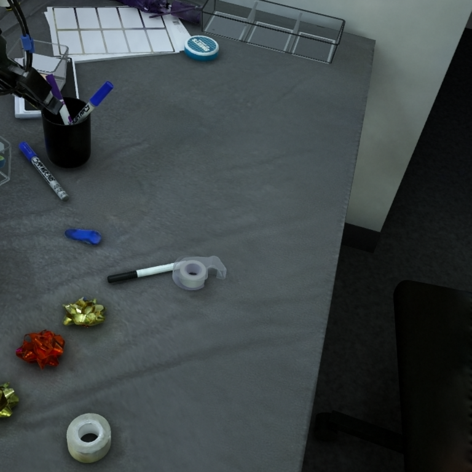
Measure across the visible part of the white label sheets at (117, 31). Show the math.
Actual size ≈ 27.8 cm
Edge pixels: (50, 31), (171, 31)
Size in the image = 171 − 50 = 121 px
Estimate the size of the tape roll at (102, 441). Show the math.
Actual size ≈ 5.9 cm
Edge pixels: (88, 413), (88, 462)
Size in the image = 462 − 413 = 49 px
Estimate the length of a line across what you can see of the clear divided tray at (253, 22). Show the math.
Actual size ≈ 35.1 cm
Edge pixels: (201, 8), (339, 42)
Size in the image = √((339 − 201)² + (42 − 8)²) = 142 px
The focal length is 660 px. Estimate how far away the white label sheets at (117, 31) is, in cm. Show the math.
Distance from the camera = focal length × actual size / size in the image = 660 × 27.8 / 121 = 151.6 cm
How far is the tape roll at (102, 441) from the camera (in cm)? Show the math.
Distance from the camera = focal length × actual size / size in the image = 660 × 5.9 / 49 = 79.5 cm
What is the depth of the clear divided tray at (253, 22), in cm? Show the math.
Distance from the camera = focal length × actual size / size in the image = 660 × 35.1 / 142 = 163.1 cm
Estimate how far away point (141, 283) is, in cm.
102.5
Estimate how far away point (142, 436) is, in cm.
84.9
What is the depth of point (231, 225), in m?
1.140
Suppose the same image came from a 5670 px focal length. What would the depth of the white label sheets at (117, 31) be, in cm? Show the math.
Distance from the camera = focal length × actual size / size in the image = 5670 × 27.8 / 121 = 1302.7 cm
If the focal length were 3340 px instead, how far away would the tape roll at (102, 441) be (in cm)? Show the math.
Distance from the camera = focal length × actual size / size in the image = 3340 × 5.9 / 49 = 402.2 cm
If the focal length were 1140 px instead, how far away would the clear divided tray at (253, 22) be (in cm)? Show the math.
Distance from the camera = focal length × actual size / size in the image = 1140 × 35.1 / 142 = 281.8 cm
